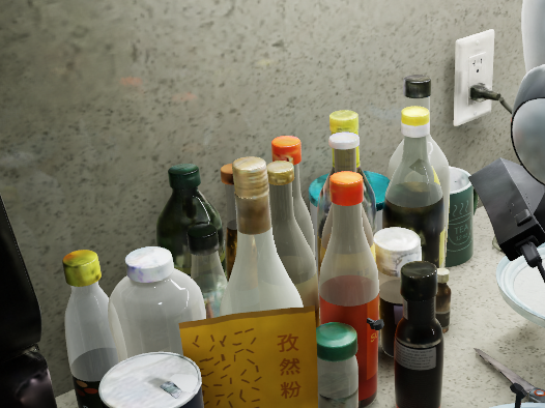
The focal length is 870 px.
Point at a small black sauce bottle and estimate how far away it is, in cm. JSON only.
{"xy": [422, 386], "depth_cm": 83.6}
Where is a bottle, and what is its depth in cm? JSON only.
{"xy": [348, 149], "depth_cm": 83.3}
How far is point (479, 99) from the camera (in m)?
1.127
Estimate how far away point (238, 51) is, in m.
0.920
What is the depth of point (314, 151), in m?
1.034
